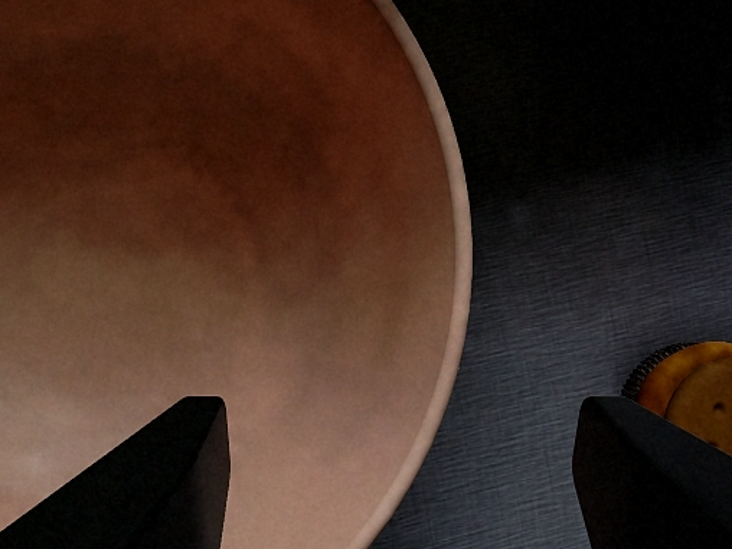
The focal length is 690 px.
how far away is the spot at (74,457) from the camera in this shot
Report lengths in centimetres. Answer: About 16.4 centimetres.
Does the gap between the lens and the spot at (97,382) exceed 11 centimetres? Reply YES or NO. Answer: YES
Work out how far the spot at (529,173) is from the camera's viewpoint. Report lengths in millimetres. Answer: It's 195 millimetres away.
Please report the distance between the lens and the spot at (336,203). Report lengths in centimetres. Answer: Depth: 16.3 centimetres.
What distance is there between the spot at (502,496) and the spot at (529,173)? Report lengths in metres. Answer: Around 0.090 metres, point to point.
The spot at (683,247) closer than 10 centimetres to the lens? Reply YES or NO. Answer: NO
